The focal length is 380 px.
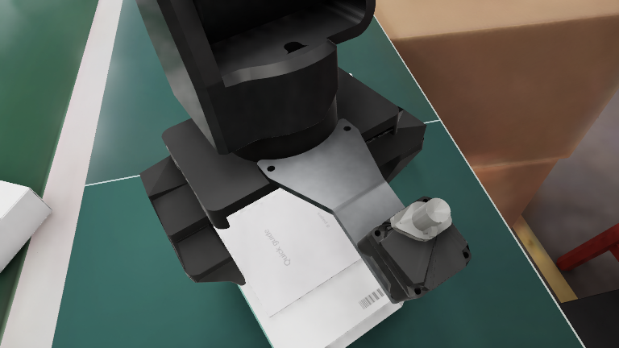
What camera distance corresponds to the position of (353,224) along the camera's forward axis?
5.56 inches

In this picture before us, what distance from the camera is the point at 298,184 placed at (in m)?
0.153

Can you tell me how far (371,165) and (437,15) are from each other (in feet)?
1.865

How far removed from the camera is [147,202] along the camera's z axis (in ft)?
1.209

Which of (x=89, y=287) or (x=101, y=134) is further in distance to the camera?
(x=101, y=134)

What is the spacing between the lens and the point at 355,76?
0.476 metres

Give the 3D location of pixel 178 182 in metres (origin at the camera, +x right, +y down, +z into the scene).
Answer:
(-0.066, 0.004, 0.194)

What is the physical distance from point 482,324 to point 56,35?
670 mm

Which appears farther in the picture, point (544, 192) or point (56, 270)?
point (544, 192)

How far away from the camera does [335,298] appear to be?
10.34 inches

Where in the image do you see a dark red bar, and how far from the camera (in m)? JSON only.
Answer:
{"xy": [575, 259], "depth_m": 1.035}

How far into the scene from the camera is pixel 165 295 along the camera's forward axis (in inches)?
12.15

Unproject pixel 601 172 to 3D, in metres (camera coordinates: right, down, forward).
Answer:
(0.992, -0.004, 1.302)

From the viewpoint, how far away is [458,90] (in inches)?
27.24

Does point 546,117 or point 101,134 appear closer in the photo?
point 101,134

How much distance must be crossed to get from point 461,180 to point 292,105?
0.901 feet

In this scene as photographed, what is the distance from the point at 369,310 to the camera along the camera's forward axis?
10.09 inches

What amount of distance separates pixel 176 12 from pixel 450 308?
276 millimetres
